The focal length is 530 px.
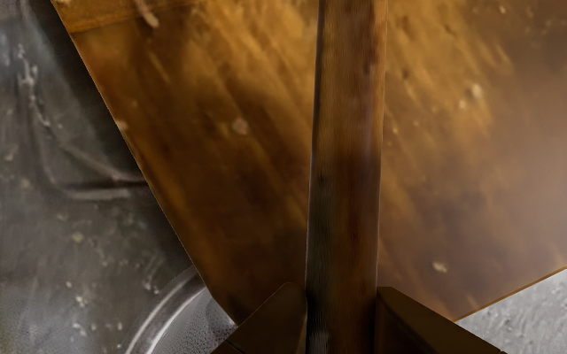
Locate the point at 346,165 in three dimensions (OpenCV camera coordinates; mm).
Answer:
(12, -2, 99)

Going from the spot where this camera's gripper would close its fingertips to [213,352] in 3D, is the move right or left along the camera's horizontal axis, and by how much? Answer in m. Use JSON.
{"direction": "left", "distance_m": 0.019}

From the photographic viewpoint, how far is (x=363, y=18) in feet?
0.323

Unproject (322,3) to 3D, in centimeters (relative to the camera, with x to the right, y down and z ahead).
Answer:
(0.7, -3.3, 10.0)

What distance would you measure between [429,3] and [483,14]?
17 mm

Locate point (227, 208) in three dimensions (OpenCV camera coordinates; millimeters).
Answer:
(-18, 10, 172)

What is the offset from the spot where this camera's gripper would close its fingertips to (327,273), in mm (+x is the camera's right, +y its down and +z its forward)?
(-1, -9, -10)

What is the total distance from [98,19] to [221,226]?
76 millimetres

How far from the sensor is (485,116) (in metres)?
0.166

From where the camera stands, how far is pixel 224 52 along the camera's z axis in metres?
0.167

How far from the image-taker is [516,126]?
0.166 m

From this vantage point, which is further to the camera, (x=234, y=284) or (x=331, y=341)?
(x=234, y=284)

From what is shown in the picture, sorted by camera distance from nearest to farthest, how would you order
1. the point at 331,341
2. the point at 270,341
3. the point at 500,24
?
the point at 270,341 < the point at 331,341 < the point at 500,24

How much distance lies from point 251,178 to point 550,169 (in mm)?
95

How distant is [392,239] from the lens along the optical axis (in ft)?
0.560

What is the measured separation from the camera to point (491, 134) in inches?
6.56

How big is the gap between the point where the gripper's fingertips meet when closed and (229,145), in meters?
0.075

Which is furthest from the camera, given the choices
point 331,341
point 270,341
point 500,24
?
point 500,24

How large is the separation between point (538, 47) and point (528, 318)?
196 millimetres

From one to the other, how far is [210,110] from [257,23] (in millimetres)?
31

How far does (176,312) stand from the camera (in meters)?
0.198

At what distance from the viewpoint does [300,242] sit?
172 millimetres

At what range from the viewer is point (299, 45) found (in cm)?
16.6

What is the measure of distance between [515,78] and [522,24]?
0.017m

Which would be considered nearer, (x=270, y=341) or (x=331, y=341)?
(x=270, y=341)

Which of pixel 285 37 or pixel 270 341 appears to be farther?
pixel 285 37

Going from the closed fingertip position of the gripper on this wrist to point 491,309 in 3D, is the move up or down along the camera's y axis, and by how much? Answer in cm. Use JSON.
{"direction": "down", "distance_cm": 4.9}
